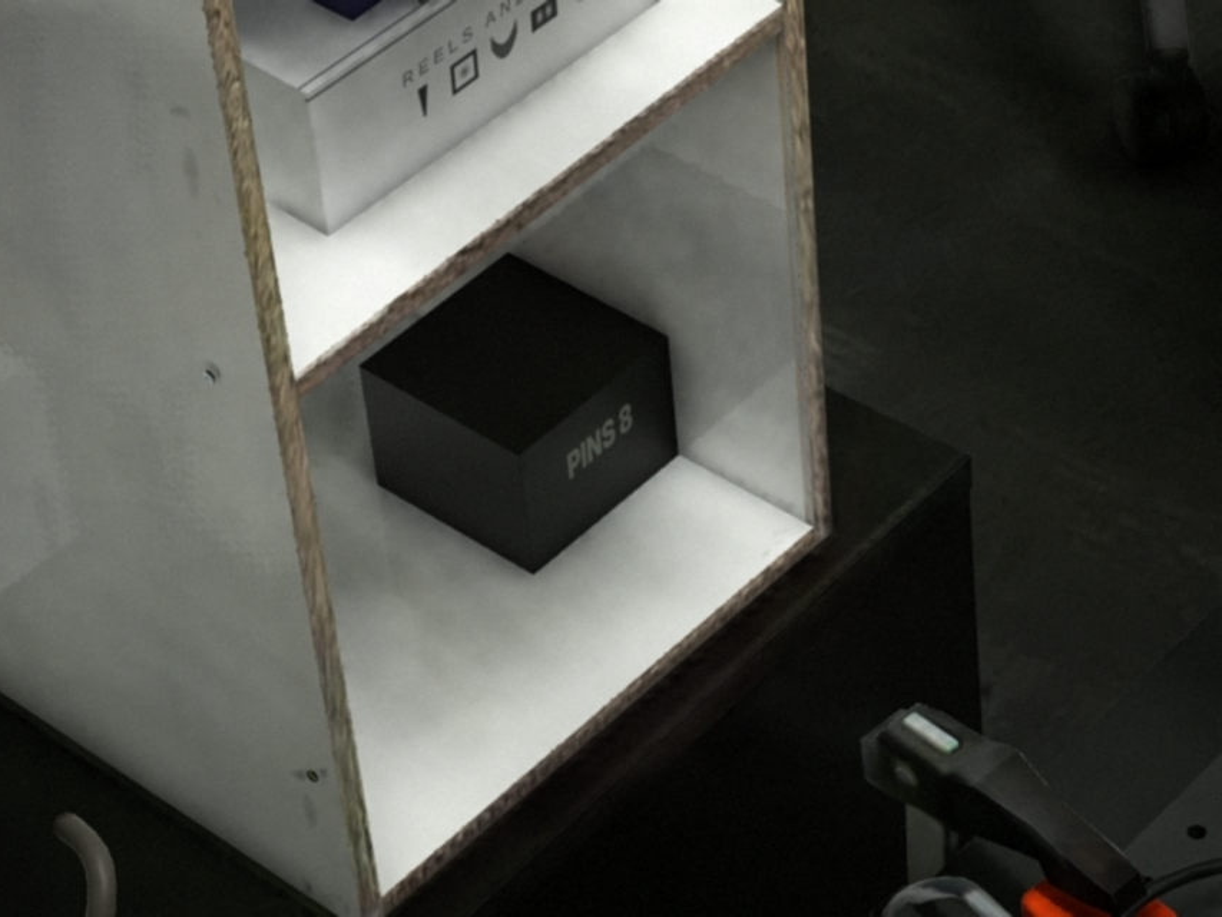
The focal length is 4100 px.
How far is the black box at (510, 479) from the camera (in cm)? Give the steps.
Real size ≈ 13.1 cm
Endpoints: (388, 491), (665, 465)
Size in the image = √((665 - 388)² + (491 - 465)²) = 278 px
Depth = focal length × real size / size in the image = 4100 × 13.1 / 278 = 193.2 cm
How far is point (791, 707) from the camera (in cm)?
189.7
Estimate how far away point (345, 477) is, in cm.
194.1
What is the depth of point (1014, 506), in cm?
259.8
